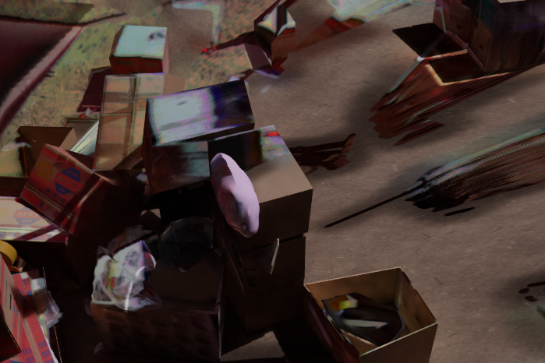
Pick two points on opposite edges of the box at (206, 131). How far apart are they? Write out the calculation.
Physical size ≈ 47.7 cm
Opposite edges: (141, 148), (254, 120)
Size in pixels = √((254 - 141)² + (148 - 120)²) = 116 px
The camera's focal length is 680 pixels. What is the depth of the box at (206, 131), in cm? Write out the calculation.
Depth = focal length × physical size / size in pixels = 680 × 47.7 / 116 = 279.6 cm
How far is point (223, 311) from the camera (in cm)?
284.3
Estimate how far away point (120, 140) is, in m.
2.895
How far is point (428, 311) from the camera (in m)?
2.750
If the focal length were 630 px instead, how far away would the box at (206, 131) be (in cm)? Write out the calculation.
Depth = focal length × physical size / size in pixels = 630 × 47.7 / 116 = 259.1 cm
